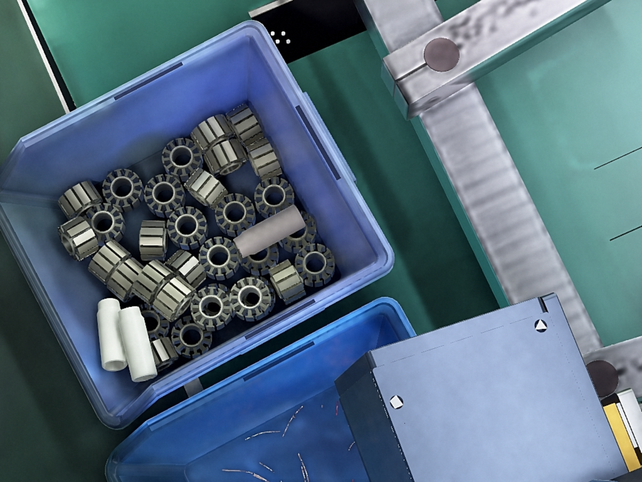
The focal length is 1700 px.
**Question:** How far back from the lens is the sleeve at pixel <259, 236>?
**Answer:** About 73.1 centimetres

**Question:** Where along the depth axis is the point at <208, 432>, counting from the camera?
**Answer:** About 71.0 centimetres

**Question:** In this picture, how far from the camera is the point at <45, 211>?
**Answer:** About 74.8 centimetres

